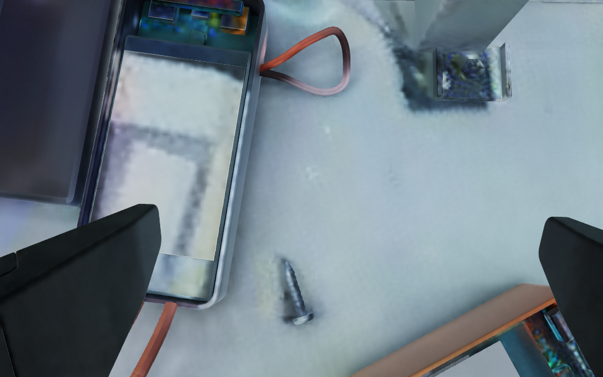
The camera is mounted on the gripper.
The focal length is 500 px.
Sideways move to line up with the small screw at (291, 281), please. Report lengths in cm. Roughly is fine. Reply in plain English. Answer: Lining my fingers up with the small screw at (291, 281) takes a sideways move of 2 cm left.
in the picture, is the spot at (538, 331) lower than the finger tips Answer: Yes.
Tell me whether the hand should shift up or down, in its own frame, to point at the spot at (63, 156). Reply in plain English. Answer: In the end effector's frame, pointing straight at the spot at (63, 156) requires the gripper to move down.
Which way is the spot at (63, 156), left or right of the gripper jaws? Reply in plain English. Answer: The spot at (63, 156) lies to the gripper's left.
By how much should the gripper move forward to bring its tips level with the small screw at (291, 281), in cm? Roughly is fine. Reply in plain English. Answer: The forward distance from the fingertips along the tool axis to the small screw at (291, 281) is 10 cm.
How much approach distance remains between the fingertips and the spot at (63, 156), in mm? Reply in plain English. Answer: Along where the gripper points, the separation between its tips and the spot at (63, 156) is 125 mm.
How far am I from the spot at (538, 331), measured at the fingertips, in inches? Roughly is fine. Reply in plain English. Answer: Straight-line range from the fingertips to the spot at (538, 331): 6 in.
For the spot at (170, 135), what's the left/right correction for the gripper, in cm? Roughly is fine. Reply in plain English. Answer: Compared with the fingertips, the spot at (170, 135) sits off to the side by 7 cm left.
